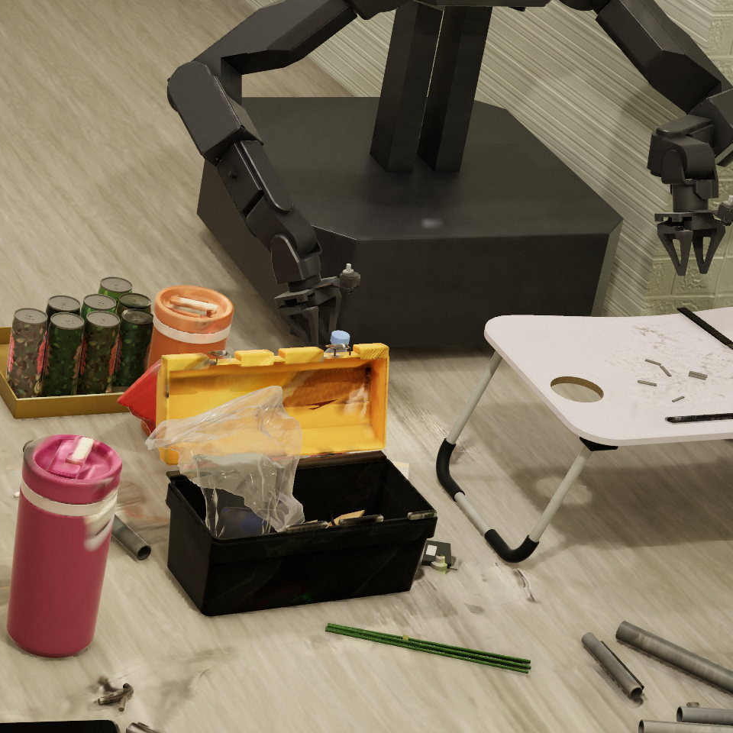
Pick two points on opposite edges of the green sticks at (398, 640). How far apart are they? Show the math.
True span ~ 29.7 cm
Endpoints: (327, 626), (531, 667)
Span in the image = sqrt((531 - 327)**2 + (667 - 626)**2) = 208 px
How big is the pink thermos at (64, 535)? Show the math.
True span ~ 30.9 cm
Endpoints: (52, 658), (75, 435)
Span in the image = sqrt((75 - 52)**2 + (658 - 435)**2) = 224 px
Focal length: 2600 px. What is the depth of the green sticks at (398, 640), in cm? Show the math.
Depth = focal length * true span / span in the image = 2600 * 29.7 / 208 = 371.2 cm
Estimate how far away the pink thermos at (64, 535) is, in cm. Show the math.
Depth = focal length * true span / span in the image = 2600 * 30.9 / 224 = 358.7 cm
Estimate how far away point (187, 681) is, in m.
3.566
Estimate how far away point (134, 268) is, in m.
4.702
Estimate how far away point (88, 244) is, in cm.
476.2
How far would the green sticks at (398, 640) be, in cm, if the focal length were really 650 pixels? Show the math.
Depth = focal length * true span / span in the image = 650 * 29.7 / 208 = 92.8 cm
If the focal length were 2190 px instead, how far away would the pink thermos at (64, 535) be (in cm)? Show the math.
Depth = focal length * true span / span in the image = 2190 * 30.9 / 224 = 302.1 cm
